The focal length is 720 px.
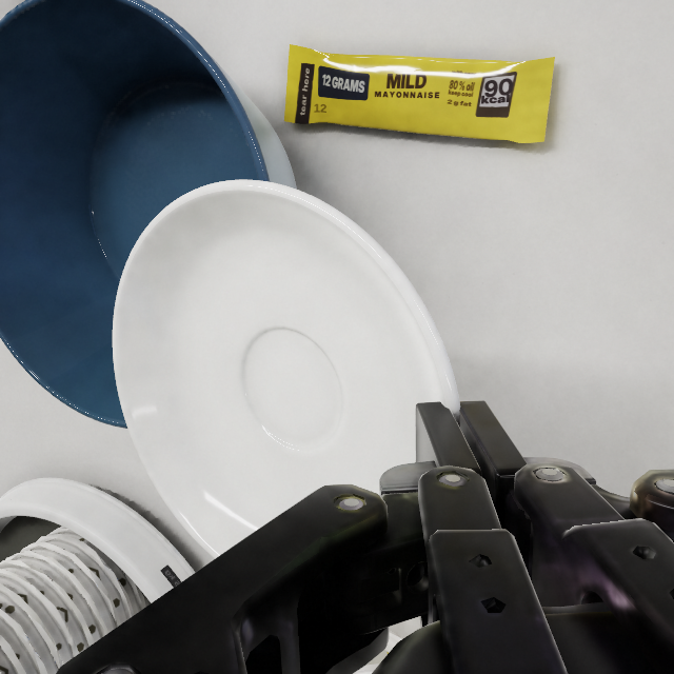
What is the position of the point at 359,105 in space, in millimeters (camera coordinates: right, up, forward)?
(9, 91, 284)

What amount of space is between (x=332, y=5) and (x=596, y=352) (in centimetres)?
17.1

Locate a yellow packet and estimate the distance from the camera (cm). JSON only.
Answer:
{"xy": [507, 100], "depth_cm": 25.9}

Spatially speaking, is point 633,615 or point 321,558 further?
point 321,558

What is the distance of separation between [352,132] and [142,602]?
281mm

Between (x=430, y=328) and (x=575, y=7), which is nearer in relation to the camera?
(x=430, y=328)

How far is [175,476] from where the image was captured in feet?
0.765

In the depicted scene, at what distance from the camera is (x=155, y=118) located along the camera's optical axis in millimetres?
339

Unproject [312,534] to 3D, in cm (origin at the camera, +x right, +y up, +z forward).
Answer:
(-0.4, -3.0, 10.9)

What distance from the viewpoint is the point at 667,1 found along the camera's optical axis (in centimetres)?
23.4

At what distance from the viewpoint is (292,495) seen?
0.714ft

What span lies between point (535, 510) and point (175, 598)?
58mm

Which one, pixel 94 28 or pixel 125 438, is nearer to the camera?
pixel 94 28

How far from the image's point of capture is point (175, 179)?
344 millimetres

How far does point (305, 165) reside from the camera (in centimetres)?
31.3

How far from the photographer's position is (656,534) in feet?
0.324

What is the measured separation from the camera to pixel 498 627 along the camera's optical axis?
3.24 inches

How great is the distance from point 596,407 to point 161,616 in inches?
8.80
